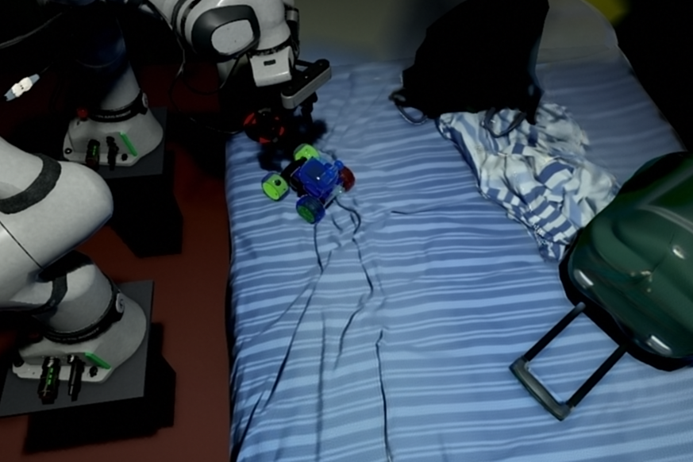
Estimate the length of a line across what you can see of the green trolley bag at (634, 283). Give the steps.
Real span ~ 32.6 cm
Edge pixels: (603, 209), (672, 370)
Apparent span = sqrt((672 - 603)**2 + (370 - 209)**2) = 175 px
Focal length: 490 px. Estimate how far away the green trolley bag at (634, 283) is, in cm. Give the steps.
Distance from the camera = focal length * real span / apparent span = 490 * 32.6 / 175 = 91.3 cm
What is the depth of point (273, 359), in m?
0.910
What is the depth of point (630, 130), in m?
1.277
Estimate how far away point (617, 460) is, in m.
0.834
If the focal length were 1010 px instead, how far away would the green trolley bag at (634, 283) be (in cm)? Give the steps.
Distance from the camera = focal length * real span / apparent span = 1010 * 32.6 / 175 = 188.1 cm
